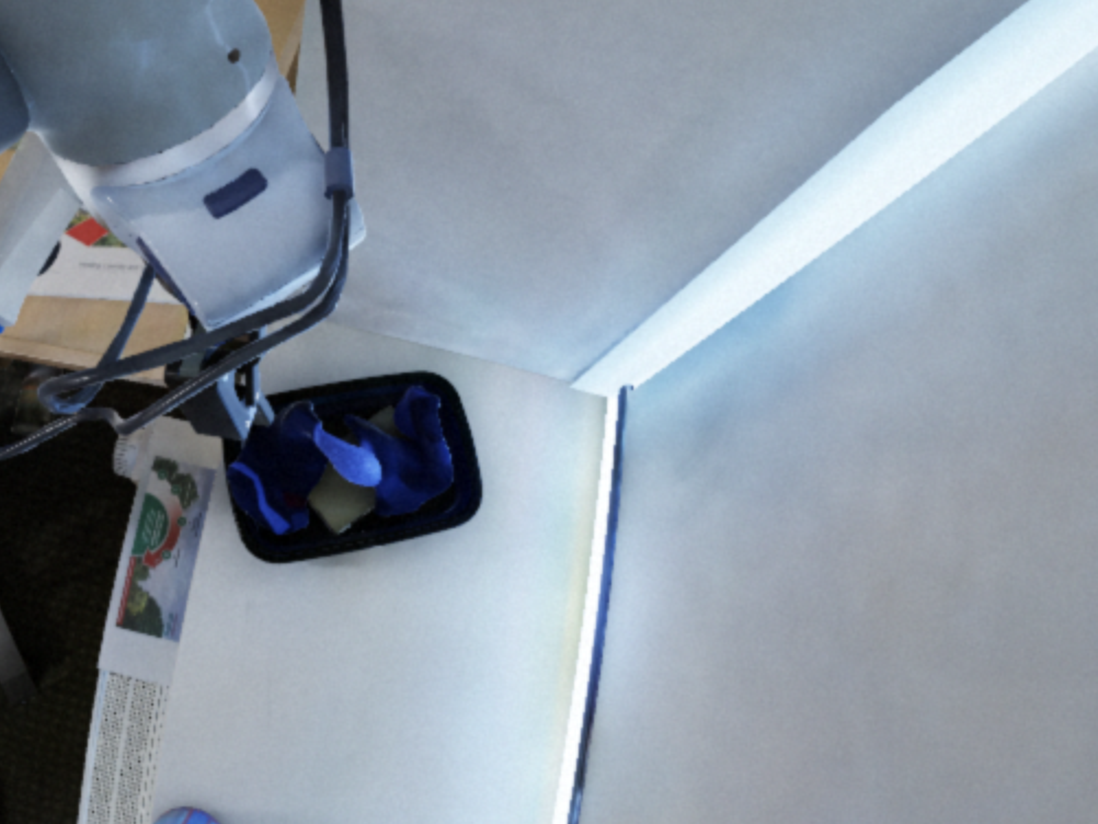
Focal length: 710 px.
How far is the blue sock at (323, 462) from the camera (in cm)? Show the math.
Real size ≈ 18.9 cm
Edges: (228, 479), (444, 441)
Size in pixels = √((444 - 228)² + (479 - 441)²) = 219 px
Depth = focal length × real size / size in pixels = 710 × 18.9 / 219 = 61.3 cm
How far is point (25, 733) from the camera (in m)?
1.146
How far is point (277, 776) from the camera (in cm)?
57.1
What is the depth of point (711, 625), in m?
0.472
